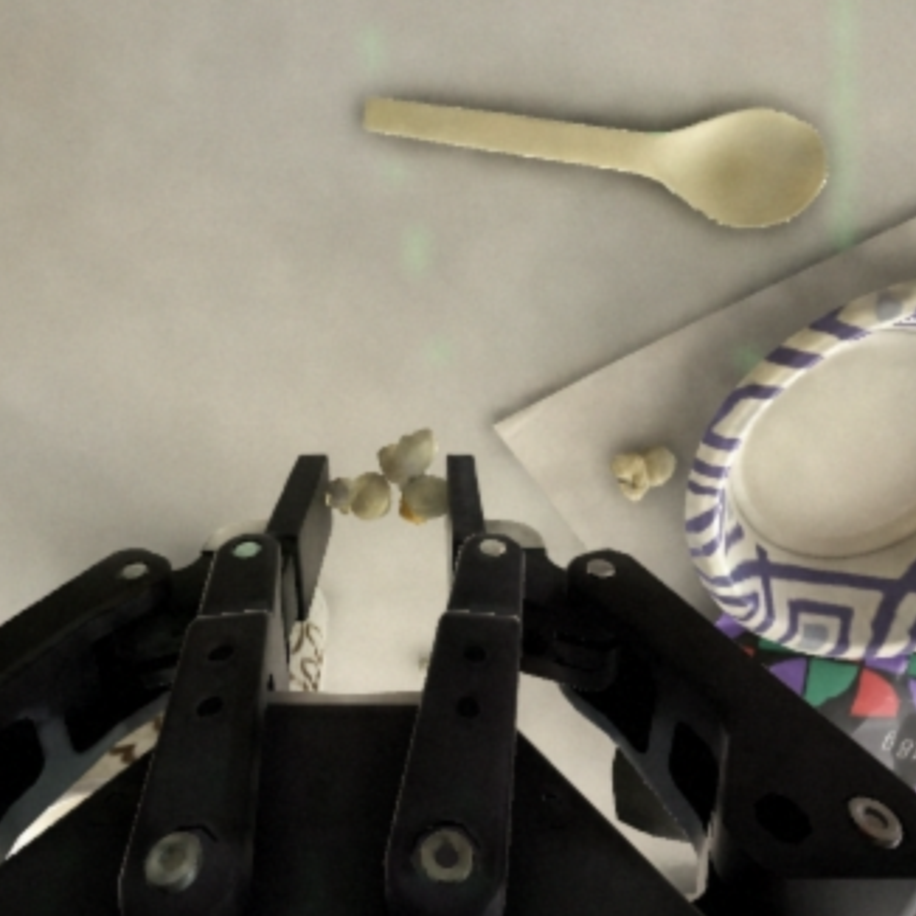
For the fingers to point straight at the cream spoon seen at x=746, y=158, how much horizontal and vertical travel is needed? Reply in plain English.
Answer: 11.5 centimeters right and 7.7 centimeters up should do it.
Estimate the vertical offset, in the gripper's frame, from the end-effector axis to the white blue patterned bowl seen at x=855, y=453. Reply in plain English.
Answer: The gripper's vertical error to the white blue patterned bowl seen at x=855, y=453, expressed in its own frame, is 3.3 centimeters down.
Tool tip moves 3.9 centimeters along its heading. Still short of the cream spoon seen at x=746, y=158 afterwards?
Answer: Yes
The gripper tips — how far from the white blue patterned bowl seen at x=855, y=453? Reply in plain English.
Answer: It measures 20.1 centimeters.
